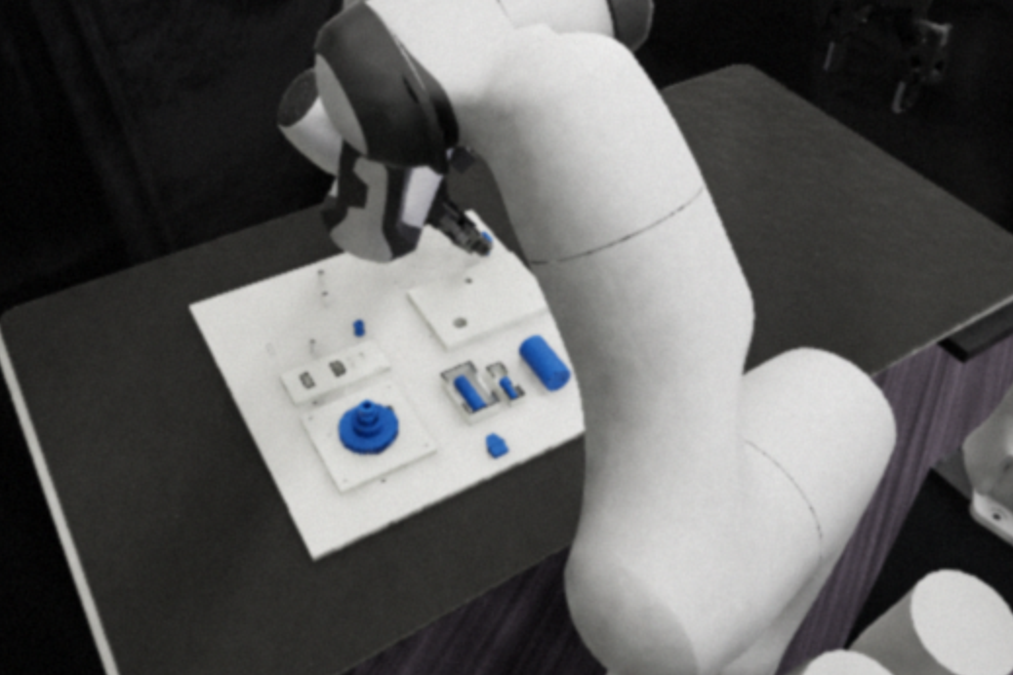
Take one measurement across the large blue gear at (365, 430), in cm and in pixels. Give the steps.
Physical size ≈ 6.1 cm
Endpoints: (338, 433), (397, 427)
Size in the image = √((397 − 338)² + (433 − 427)²) = 59 px
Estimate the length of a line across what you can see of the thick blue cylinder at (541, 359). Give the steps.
Physical size ≈ 6.6 cm
Endpoints: (525, 339), (563, 385)
Size in the image = √((563 − 525)² + (385 − 339)²) = 60 px
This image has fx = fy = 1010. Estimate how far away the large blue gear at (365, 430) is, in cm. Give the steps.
Depth = focal length × physical size / size in the image = 1010 × 6.1 / 59 = 104.4 cm
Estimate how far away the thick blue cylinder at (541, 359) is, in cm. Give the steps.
Depth = focal length × physical size / size in the image = 1010 × 6.6 / 60 = 111.1 cm
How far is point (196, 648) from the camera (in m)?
0.877
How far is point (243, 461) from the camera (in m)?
1.032
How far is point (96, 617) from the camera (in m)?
0.899
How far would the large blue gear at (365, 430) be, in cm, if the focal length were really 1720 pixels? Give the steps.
Depth = focal length × physical size / size in the image = 1720 × 6.1 / 59 = 177.8 cm
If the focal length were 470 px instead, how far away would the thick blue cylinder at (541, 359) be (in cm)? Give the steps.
Depth = focal length × physical size / size in the image = 470 × 6.6 / 60 = 51.7 cm
